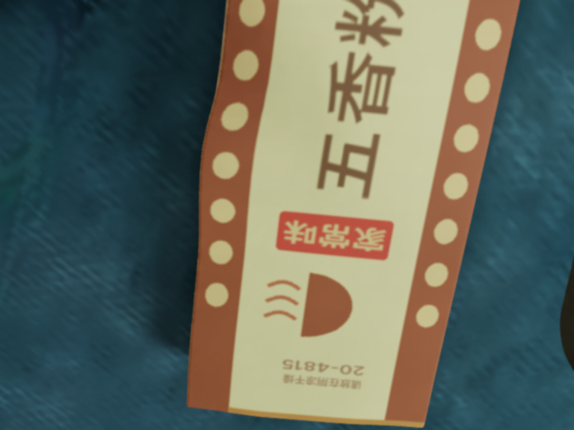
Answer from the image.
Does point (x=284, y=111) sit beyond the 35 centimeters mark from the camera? No.
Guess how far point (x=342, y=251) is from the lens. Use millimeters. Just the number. 155
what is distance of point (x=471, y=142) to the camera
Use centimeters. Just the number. 14.6
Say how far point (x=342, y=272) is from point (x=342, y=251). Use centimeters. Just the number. 0.6
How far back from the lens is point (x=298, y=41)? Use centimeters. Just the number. 13.7
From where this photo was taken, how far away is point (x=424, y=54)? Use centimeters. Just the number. 13.9
